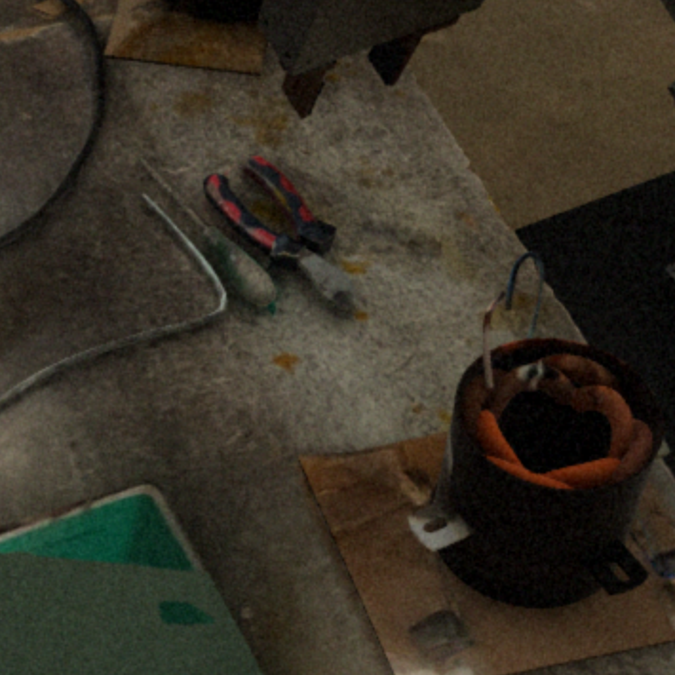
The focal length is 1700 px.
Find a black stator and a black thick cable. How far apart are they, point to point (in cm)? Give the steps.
Black stator: pixel (592, 518), depth ≈ 98.9 cm
Black thick cable: pixel (92, 35), depth ≈ 142.4 cm
Gap across the image ≈ 48.8 cm
Depth gap = 142.4 - 98.9 = 43.5 cm
Total distance = √(gap across the image² + depth gap²) = √(48.8² + 43.5²) = 65.4 cm
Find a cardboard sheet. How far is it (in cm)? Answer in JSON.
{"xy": [158, 35], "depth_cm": 144.1}
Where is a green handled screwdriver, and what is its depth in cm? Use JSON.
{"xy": [244, 269], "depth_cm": 122.5}
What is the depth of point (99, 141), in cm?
135.4
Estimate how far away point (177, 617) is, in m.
1.030
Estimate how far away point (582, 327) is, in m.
2.007
